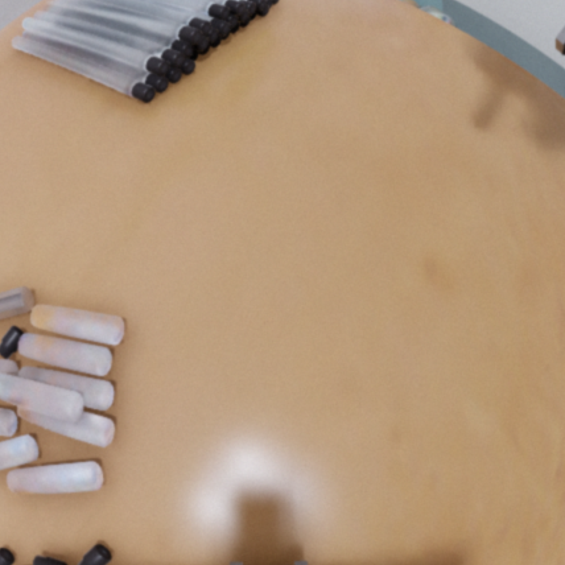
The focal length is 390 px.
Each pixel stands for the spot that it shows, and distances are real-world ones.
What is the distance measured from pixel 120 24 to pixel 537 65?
1095 mm

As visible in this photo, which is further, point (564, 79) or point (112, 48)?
point (564, 79)

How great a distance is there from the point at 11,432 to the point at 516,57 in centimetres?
119.0

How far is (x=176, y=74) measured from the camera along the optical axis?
0.591ft

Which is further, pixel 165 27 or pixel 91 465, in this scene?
pixel 165 27

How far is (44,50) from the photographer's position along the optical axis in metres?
0.185

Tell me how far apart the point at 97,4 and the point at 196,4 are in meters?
0.066

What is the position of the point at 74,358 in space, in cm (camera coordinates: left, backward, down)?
(7.3, -12.3, 2.6)

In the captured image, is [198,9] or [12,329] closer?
[12,329]

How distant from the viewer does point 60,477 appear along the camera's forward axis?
4.21 inches

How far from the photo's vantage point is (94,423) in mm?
115

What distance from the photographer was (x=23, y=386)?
0.359 feet

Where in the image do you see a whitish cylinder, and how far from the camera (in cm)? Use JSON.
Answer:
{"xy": [25, 481], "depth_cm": 10.5}

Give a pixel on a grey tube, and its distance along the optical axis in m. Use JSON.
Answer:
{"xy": [89, 67], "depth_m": 0.178}

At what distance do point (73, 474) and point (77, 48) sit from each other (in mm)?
230

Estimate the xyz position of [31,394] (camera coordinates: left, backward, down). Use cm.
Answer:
(8.4, -10.8, 3.7)

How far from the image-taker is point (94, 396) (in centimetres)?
11.8

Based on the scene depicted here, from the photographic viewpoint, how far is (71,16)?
7.53 inches

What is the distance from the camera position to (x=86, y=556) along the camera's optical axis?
0.329 ft
